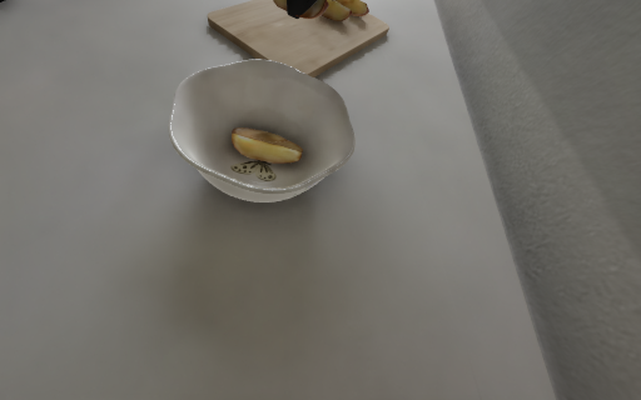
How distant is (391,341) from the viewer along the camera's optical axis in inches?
6.50

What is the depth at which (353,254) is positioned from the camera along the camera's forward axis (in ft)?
0.627

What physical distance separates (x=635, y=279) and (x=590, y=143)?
0.315ft

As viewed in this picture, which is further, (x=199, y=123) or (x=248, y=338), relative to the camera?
(x=199, y=123)

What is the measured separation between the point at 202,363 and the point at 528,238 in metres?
0.262

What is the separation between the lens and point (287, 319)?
0.524ft

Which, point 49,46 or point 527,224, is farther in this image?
point 49,46

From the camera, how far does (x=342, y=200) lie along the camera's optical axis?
0.703 ft

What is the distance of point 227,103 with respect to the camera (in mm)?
200

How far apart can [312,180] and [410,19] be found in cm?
44.4

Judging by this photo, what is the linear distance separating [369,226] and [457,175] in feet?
0.402

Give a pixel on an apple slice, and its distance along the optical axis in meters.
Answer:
(257, 143), 0.196 meters

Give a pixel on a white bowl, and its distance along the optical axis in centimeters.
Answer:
(203,101), 18.4 centimeters

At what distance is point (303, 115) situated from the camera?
0.713 ft

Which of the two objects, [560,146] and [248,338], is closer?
[248,338]

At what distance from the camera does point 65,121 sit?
0.658 ft

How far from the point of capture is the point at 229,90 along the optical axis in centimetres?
19.6

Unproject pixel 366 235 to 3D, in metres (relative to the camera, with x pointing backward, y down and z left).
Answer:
(-0.202, 0.029, -0.037)

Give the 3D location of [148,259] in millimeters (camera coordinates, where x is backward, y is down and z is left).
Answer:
(-162, 38, 111)
